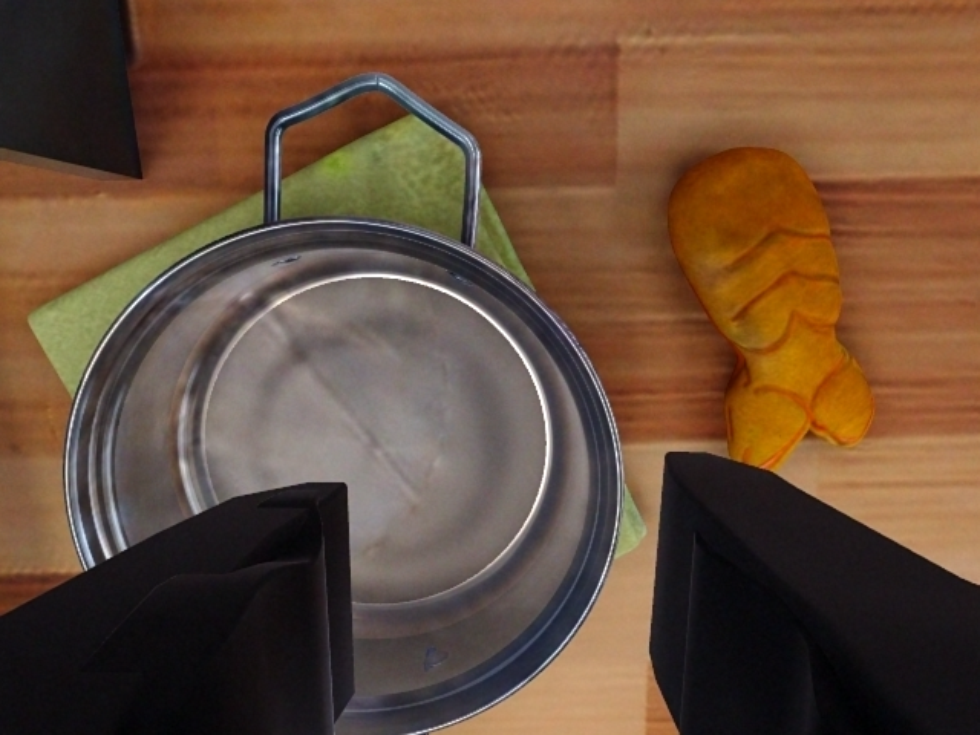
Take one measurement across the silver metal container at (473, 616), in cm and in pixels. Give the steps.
Actual span ≈ 9.7 cm
Edge pixels: (163, 271), (603, 584)
Apparent span = √((603 - 163)² + (584 - 271)²) = 540 px
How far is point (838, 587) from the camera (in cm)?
4.1
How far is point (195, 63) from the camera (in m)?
0.130
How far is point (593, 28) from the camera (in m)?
0.128
